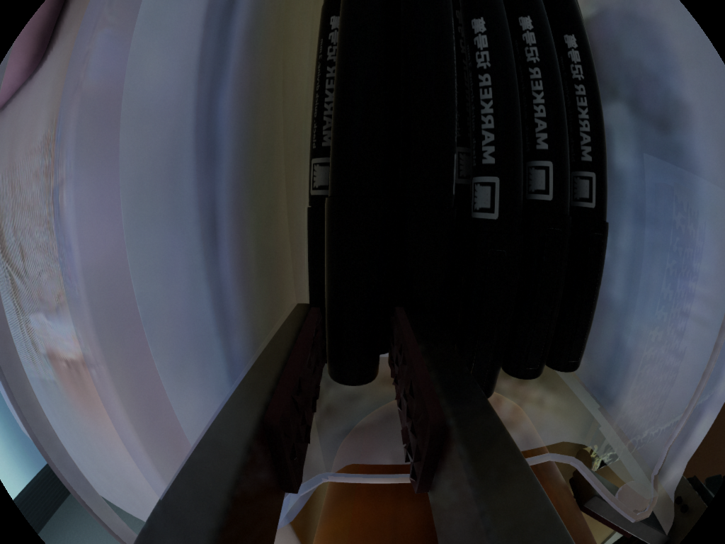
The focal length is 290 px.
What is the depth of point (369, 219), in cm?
6.0
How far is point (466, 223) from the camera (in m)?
0.072
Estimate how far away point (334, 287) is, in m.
0.065
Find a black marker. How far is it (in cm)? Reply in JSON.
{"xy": [364, 168], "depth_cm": 5.8}
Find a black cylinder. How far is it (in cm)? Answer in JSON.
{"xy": [349, 248], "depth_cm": 6.1}
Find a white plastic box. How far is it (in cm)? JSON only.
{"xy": [196, 122], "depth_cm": 2.3}
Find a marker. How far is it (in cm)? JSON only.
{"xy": [491, 183], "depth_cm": 5.9}
